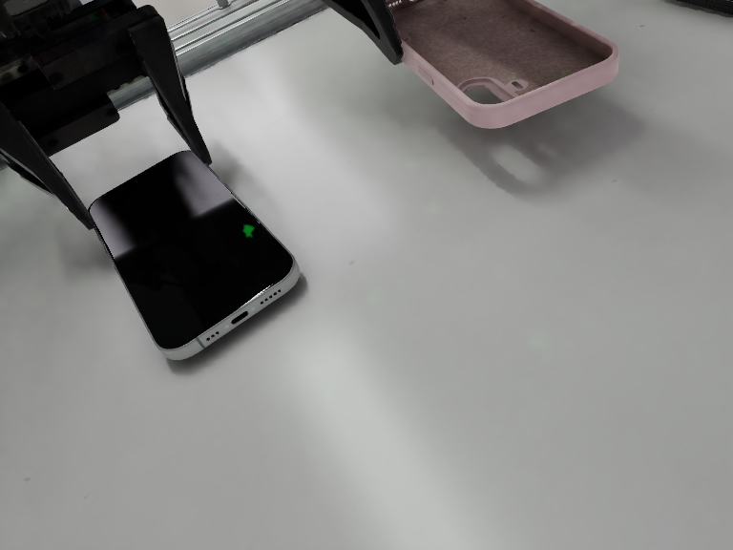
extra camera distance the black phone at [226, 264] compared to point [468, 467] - 8.8 centimeters.
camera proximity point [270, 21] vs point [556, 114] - Point [556, 114].
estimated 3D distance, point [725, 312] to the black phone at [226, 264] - 20.3 centimeters.
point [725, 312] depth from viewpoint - 19.4 centimeters.
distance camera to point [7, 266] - 35.6 centimeters.
